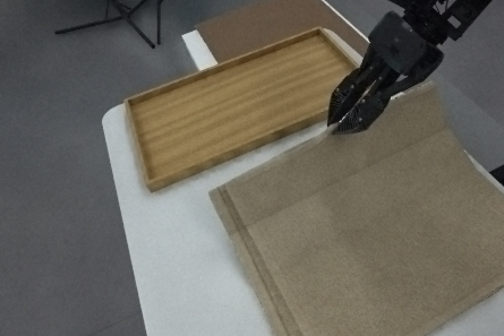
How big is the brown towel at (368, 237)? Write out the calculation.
Physical span: about 40.0 cm
Endpoints: (258, 298), (483, 176)
Span in the image = sqrt((483 - 258)^2 + (298 - 176)^2) = 256 px
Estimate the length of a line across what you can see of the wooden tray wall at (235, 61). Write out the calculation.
Physical span: about 46.3 cm
Endpoints: (129, 102), (319, 30)
Span in the image = sqrt((319 - 129)^2 + (102 - 30)^2) = 203 px
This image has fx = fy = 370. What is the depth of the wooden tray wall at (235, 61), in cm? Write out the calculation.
Depth = focal length * physical span / span in the image = 370 * 46.3 / 203 = 84.4 cm
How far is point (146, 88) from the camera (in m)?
2.14
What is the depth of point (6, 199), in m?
1.78
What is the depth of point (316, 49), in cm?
85.8
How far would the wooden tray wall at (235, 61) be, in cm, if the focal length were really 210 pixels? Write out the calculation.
Depth = focal length * physical span / span in the image = 210 * 46.3 / 203 = 47.9 cm
